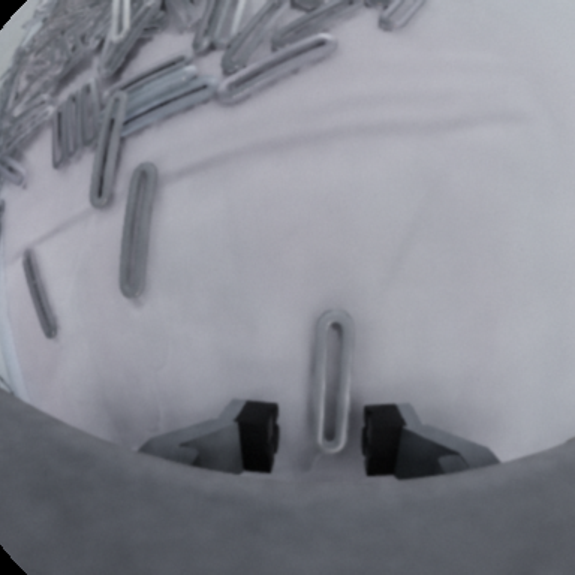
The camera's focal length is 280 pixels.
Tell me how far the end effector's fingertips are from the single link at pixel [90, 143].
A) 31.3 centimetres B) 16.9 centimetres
B) 16.9 centimetres
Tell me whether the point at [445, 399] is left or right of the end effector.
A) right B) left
A) right
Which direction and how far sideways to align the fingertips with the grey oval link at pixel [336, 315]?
0.5 centimetres to the right
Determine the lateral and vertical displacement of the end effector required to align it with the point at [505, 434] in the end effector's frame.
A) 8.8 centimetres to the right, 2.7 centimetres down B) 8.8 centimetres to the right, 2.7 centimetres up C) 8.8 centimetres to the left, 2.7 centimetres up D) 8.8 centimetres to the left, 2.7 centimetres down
A) 8.8 centimetres to the right, 2.7 centimetres down
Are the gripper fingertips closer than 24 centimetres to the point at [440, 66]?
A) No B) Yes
B) Yes
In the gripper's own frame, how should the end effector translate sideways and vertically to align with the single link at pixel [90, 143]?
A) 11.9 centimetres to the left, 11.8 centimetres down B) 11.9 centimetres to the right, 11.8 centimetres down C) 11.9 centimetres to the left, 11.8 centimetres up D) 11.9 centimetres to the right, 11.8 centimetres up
C) 11.9 centimetres to the left, 11.8 centimetres up
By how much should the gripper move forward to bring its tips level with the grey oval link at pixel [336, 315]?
1.3 centimetres
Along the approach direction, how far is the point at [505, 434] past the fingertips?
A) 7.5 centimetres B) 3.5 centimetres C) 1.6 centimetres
C) 1.6 centimetres
